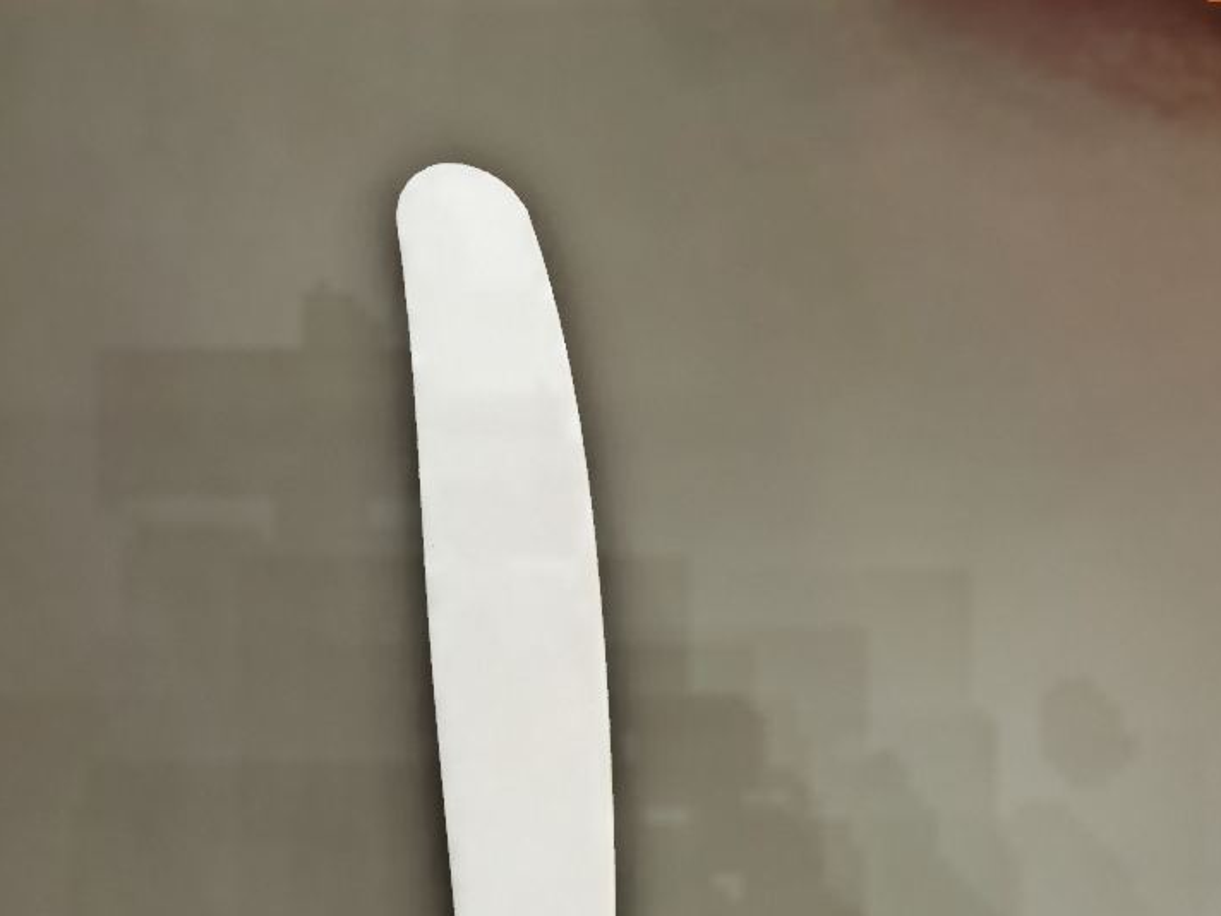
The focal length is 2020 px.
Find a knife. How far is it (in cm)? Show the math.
Location: (510, 407)
Edges: (430, 638), (603, 624)
Span in pixels = sqrt((603 - 430)^2 + (638 - 624)^2) = 174 px
Actual span: about 1.7 cm
Depth = focal length * actual span / span in pixels = 2020 * 1.7 / 174 = 19.7 cm
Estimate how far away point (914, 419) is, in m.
0.21
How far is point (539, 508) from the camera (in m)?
0.20
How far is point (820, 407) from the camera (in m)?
0.21
